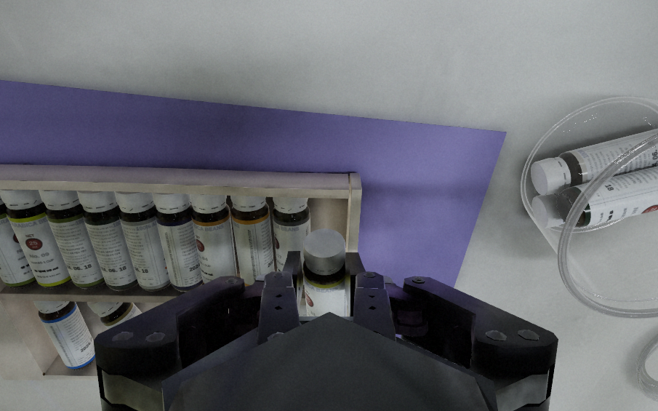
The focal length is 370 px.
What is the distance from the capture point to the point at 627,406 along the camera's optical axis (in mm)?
375

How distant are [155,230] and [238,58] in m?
0.120

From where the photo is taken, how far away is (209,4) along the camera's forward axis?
196mm

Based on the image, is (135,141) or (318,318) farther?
(135,141)

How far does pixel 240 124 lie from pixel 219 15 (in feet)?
0.192

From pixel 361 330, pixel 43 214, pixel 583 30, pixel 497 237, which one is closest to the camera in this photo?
pixel 361 330

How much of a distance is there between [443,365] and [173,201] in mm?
195

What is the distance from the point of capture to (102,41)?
0.668ft

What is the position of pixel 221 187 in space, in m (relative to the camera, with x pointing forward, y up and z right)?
(0.215, 0.010, -0.063)

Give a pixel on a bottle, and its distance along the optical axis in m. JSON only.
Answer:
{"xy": [213, 259], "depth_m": 0.243}

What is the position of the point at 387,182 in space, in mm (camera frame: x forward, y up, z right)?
(246, 15, 38)

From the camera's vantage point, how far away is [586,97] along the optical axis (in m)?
0.224

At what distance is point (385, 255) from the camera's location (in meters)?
0.275

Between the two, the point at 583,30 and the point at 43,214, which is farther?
the point at 43,214

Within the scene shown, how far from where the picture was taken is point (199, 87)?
21.7 cm

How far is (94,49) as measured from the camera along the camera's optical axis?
20.6 cm

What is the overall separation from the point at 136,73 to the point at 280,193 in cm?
10.7

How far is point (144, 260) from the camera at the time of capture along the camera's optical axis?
0.243m
